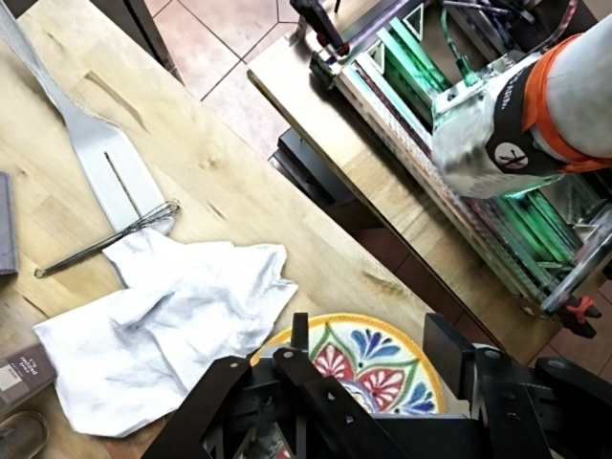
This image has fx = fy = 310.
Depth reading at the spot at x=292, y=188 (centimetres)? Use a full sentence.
In this image, the depth of the spot at x=292, y=188 is roughly 39.2 cm.
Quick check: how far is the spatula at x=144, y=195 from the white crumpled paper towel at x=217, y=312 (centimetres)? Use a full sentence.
In the real scene, the spatula at x=144, y=195 and the white crumpled paper towel at x=217, y=312 are separated by 15.9 cm, point to point.
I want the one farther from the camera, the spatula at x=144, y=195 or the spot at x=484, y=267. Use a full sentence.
Of the spatula at x=144, y=195 and the spot at x=484, y=267, the camera is farther from the spot at x=484, y=267.
